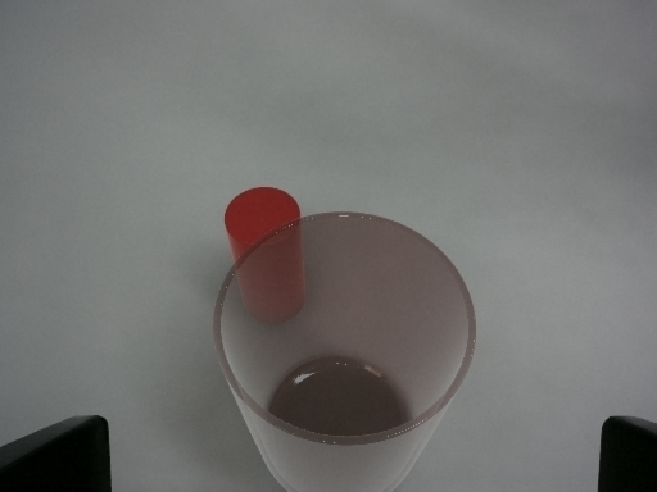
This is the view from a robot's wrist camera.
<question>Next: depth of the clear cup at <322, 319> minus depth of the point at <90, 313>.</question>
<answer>About -4.1 cm</answer>
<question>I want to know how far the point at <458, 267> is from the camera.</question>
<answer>About 26.6 cm</answer>
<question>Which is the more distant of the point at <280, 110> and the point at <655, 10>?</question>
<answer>The point at <655, 10></answer>
